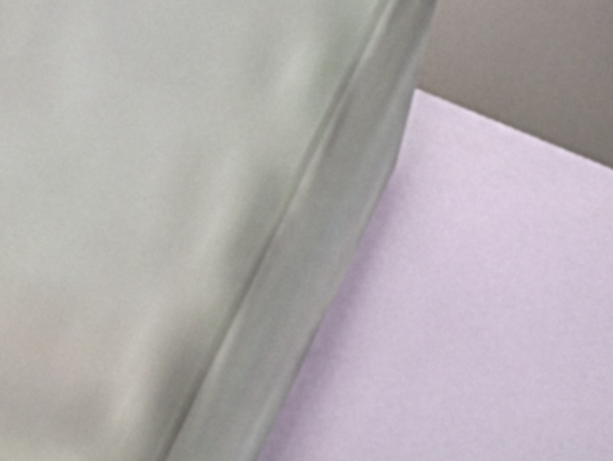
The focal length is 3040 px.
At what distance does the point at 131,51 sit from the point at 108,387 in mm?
79

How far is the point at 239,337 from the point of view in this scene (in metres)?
0.613

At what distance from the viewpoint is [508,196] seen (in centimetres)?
79.9

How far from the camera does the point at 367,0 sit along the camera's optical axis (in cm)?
63.5

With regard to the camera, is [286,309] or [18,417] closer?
[18,417]

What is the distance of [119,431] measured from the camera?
0.574 meters

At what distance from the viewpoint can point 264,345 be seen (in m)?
0.664

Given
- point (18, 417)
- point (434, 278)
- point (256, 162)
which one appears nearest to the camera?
point (18, 417)

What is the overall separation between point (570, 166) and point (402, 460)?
102mm

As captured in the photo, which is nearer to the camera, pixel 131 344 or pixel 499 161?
pixel 131 344

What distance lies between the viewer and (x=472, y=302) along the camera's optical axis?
0.780m

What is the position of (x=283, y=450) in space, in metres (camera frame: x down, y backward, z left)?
(0.054, -0.751, 0.006)

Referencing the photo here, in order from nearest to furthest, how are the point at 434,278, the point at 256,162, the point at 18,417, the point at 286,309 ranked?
the point at 18,417
the point at 256,162
the point at 286,309
the point at 434,278

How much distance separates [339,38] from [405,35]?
0.232 feet

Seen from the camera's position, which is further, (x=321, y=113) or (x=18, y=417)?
(x=321, y=113)

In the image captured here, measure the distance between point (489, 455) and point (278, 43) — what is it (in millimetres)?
169

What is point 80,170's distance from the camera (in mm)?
604

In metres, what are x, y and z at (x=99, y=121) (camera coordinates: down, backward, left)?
(-0.022, -0.611, 0.042)

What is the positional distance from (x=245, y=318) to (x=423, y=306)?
0.172 meters

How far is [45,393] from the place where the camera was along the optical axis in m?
0.576

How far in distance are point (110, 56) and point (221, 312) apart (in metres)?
0.064

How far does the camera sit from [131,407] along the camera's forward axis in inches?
22.72

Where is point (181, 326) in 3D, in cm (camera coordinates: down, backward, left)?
(1.9, -58.8, 2.4)
